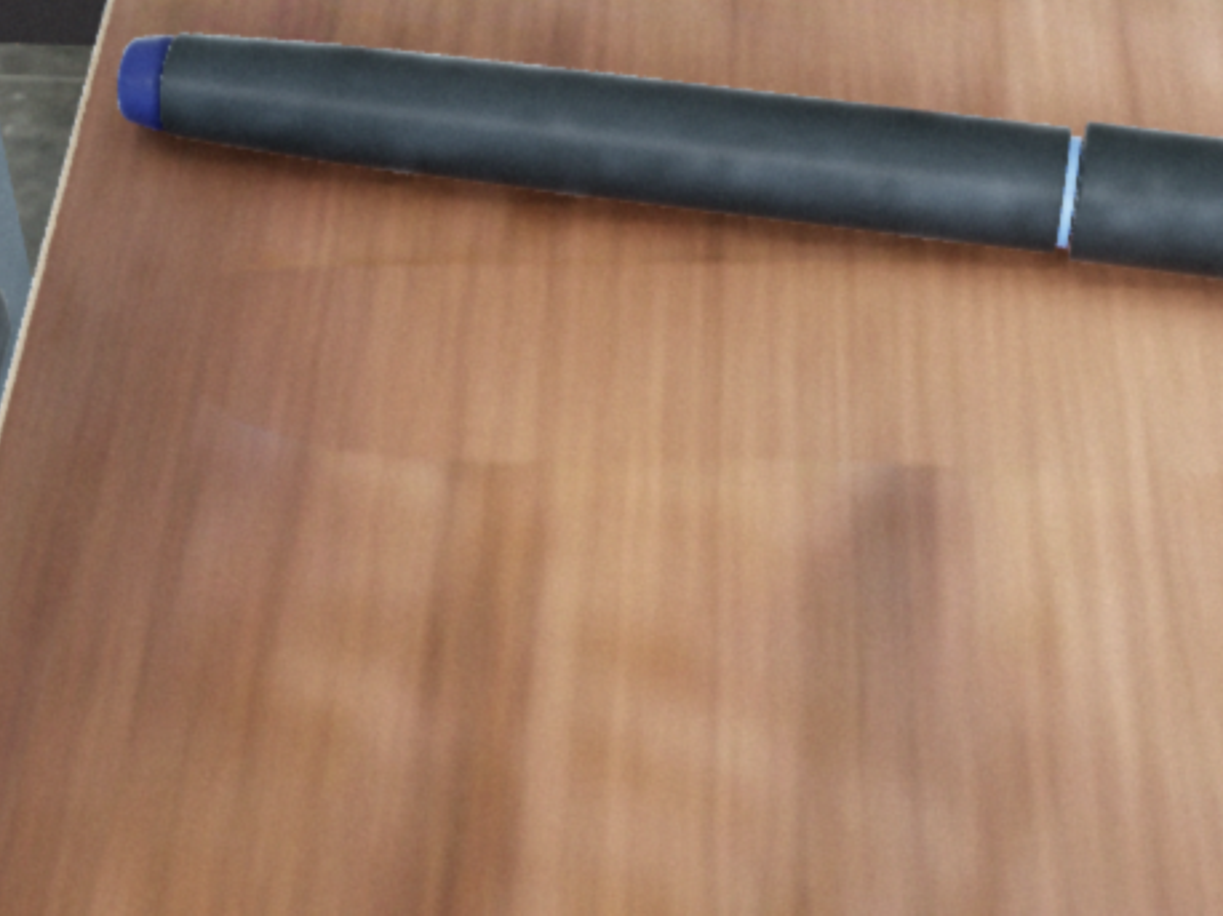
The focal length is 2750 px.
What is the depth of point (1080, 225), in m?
0.262
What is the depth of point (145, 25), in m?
0.295
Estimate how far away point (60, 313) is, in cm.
26.5
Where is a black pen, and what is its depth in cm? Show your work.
Pixel: (444, 97)
Edge pixels: (117, 75), (1065, 191)
Size in pixels = √((1065 − 117)² + (191 − 75)²) = 955 px
Physical size ≈ 9.5 cm
Distance from the camera = focal length × physical size ÷ size in pixels = 2750 × 9.5 ÷ 955 = 27.4 cm
